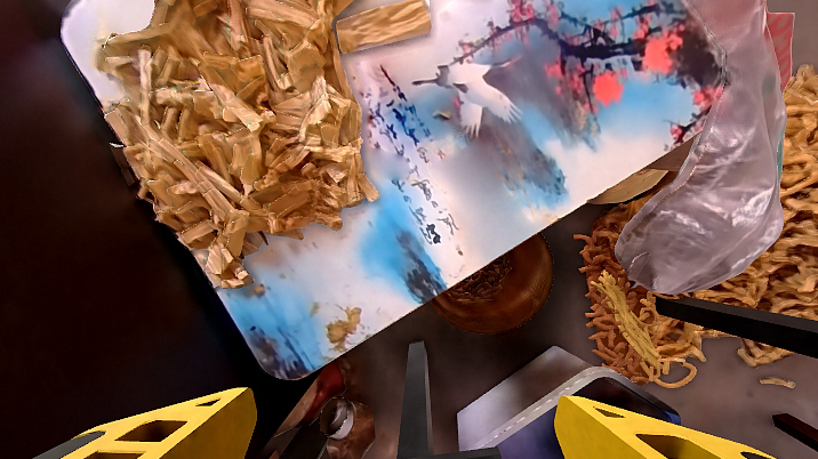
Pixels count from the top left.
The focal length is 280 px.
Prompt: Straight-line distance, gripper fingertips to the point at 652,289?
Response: 386 mm

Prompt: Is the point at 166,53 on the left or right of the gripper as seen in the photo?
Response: left

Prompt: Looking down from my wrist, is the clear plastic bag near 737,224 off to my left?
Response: no

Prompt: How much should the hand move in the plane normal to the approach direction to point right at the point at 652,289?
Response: right: 294 mm; down: 67 mm

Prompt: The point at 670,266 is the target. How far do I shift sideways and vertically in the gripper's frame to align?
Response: right: 290 mm; down: 33 mm

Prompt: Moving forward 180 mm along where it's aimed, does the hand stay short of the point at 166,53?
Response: yes

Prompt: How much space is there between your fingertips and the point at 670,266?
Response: 371 mm

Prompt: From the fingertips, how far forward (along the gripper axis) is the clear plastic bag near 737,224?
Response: 200 mm

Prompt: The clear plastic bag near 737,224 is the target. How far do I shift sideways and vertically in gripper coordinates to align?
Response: right: 309 mm; up: 19 mm

